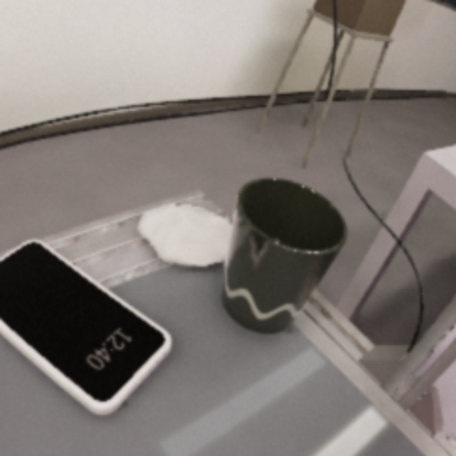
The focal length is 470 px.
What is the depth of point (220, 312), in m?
0.368
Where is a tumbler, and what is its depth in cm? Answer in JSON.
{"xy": [263, 274], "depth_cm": 31.2}
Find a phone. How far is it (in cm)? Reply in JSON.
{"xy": [36, 316], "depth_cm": 29.6}
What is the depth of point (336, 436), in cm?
32.2
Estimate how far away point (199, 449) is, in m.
0.283
